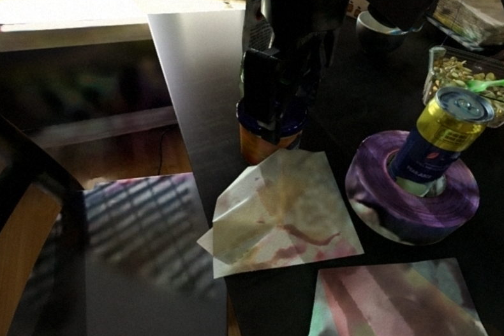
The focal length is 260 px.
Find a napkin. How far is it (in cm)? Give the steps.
Pixel: (260, 217)
Edges: (266, 159), (283, 266)
Apparent size = sqrt((283 - 266)^2 + (266 - 159)^2) = 108 px
Actual size: about 12.6 cm
Depth = focal length * actual size / apparent size = 260 * 12.6 / 108 = 30.3 cm
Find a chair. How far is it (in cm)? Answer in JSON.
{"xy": [126, 267], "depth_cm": 53.9}
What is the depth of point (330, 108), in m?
0.46
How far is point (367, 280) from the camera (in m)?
0.28
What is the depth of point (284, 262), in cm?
28.1
